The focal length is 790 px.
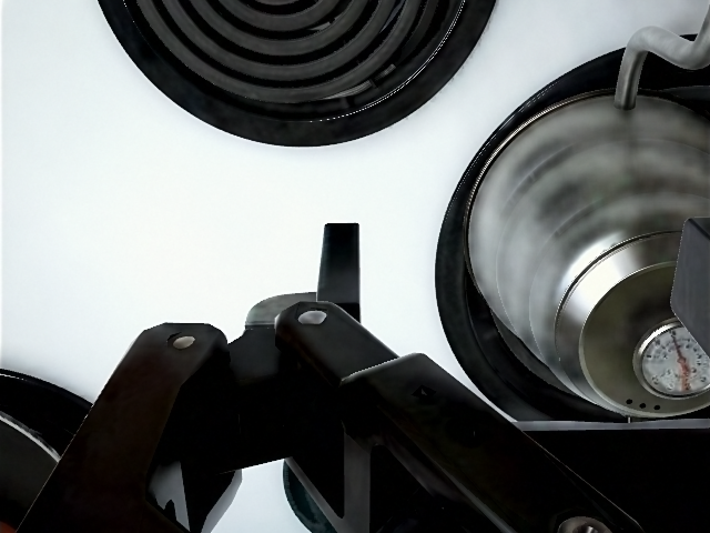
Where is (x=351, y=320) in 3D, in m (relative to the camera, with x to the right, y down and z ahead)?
(-0.001, 0.008, 0.117)

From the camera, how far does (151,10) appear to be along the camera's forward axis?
1.176ft

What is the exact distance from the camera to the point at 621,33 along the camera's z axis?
1.213ft

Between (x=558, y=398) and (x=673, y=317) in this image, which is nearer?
(x=673, y=317)

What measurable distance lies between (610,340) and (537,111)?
0.421 feet

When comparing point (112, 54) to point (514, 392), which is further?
point (514, 392)

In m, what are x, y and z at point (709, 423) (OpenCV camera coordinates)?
(0.045, 0.020, 0.099)

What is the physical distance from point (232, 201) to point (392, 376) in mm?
330

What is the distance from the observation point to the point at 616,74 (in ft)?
1.219

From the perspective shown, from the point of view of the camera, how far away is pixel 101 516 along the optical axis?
0.082 meters

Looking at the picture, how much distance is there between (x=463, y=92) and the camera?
38.5 cm

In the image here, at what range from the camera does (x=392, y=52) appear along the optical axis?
36.5 cm

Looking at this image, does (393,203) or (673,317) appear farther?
(393,203)

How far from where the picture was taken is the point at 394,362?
0.100 meters

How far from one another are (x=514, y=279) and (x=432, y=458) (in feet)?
0.887

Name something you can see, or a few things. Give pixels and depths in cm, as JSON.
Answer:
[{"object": "silver kettle", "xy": [527, 210], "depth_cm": 34.5}]

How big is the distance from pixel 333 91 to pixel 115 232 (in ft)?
0.477

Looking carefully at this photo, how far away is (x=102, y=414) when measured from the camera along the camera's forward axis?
0.321ft
